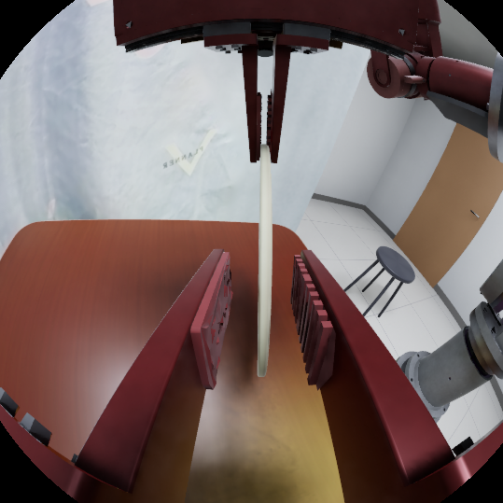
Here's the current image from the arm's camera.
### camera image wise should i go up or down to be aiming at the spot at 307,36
Up

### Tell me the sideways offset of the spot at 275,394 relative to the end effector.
Right: 1.6 cm

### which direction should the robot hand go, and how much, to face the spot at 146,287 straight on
Left: 14.7 cm, down: 9.3 cm

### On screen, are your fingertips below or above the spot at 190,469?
Above

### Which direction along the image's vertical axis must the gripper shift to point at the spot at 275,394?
Down

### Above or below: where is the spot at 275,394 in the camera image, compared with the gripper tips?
Below

